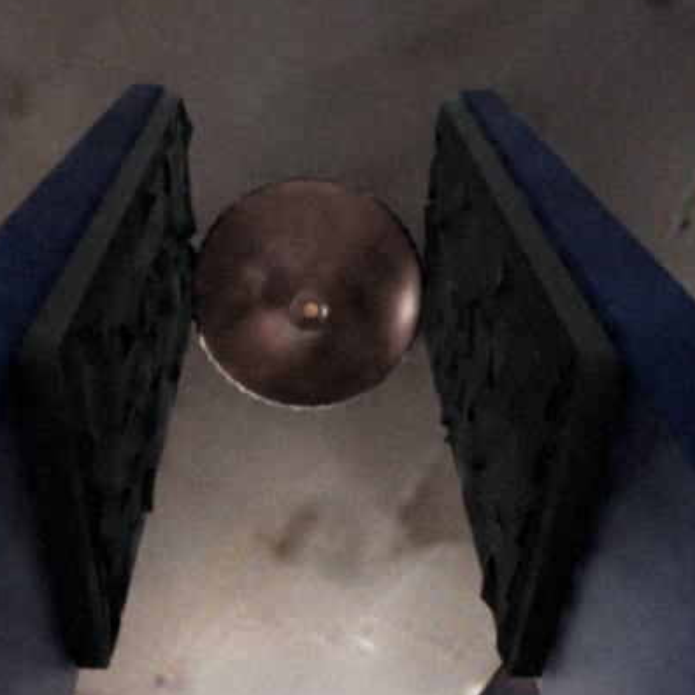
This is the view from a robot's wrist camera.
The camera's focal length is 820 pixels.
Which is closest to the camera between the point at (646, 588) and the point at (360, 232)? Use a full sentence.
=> Between the point at (646, 588) and the point at (360, 232), the one that comes first in depth is the point at (646, 588).
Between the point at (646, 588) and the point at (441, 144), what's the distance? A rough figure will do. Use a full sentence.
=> The vector from the point at (646, 588) to the point at (441, 144) has a length of 5 centimetres.
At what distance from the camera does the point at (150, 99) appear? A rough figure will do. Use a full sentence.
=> Measured from the camera, the point at (150, 99) is 8 centimetres away.
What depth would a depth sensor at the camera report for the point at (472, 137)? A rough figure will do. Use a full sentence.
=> Looking through the camera, the point at (472, 137) is about 7 centimetres away.
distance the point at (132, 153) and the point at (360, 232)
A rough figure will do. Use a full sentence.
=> Going straight from the point at (132, 153) to the point at (360, 232) covers 3 centimetres.
